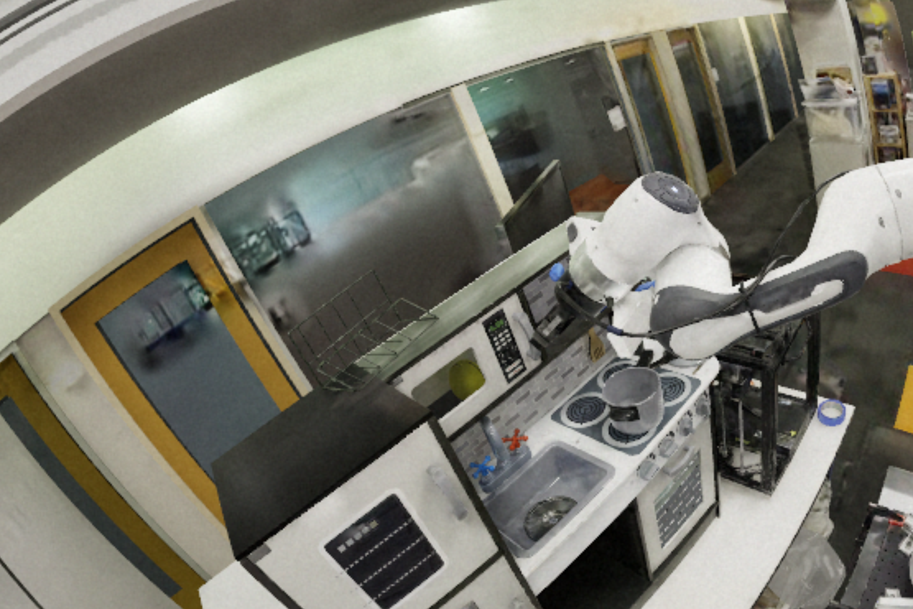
Width-wise, the grey pot @ (639, 390) comes in at 4.6 inches.
The grey pot @ (639, 390) is at a depth of 39.1 inches.
